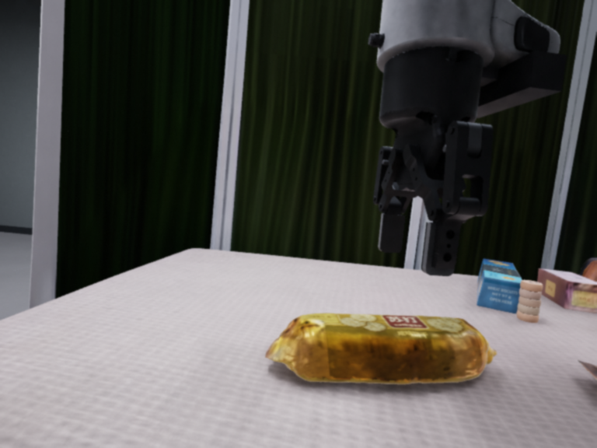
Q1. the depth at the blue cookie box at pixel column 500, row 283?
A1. Approximately 487 millimeters

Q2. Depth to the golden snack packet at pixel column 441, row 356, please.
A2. Approximately 266 millimeters

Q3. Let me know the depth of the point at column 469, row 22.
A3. Approximately 225 millimeters

